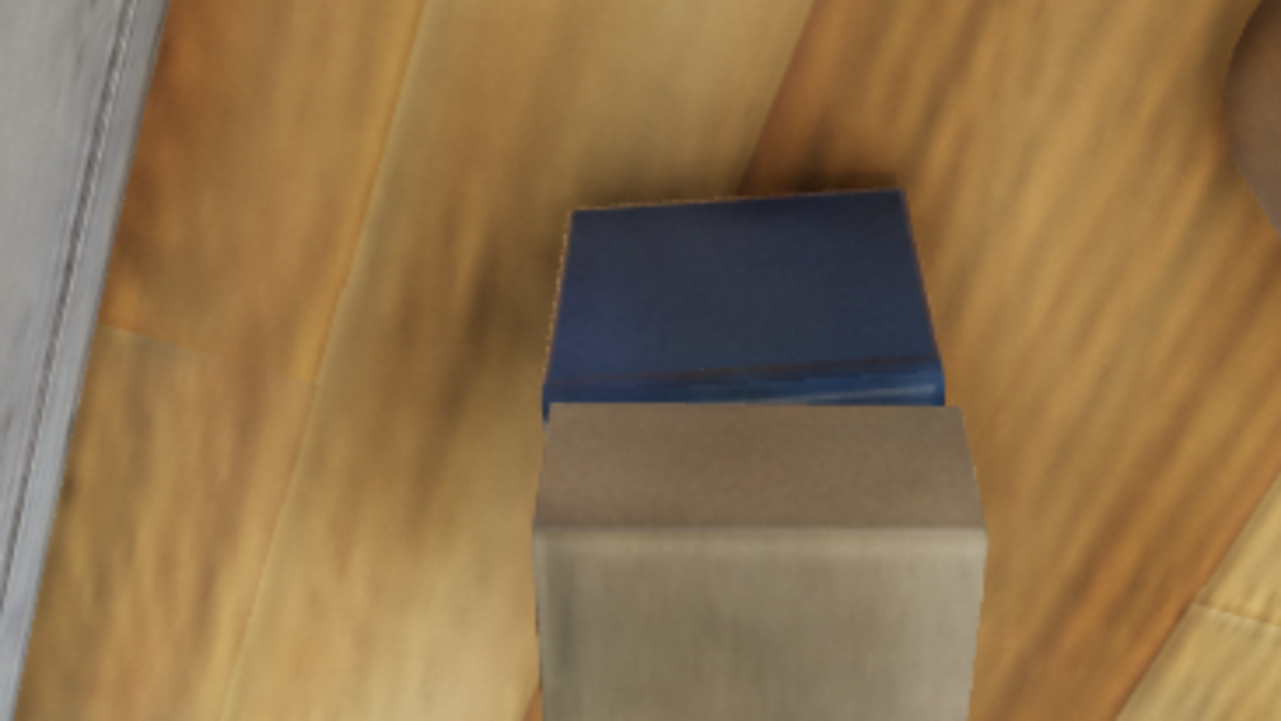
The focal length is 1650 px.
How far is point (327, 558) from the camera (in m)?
0.162
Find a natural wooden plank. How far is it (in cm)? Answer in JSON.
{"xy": [806, 547], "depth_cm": 10.4}
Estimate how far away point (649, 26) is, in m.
0.134
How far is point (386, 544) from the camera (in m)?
0.162
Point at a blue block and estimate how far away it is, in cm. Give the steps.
Pixel: (708, 323)
Edges: (553, 318), (927, 295)
Apparent span = sqrt((927 - 553)^2 + (318 - 295)^2) = 375 px
Actual span ≈ 2.8 cm
Depth = focal length * actual span / apparent span = 1650 * 2.8 / 375 = 12.3 cm
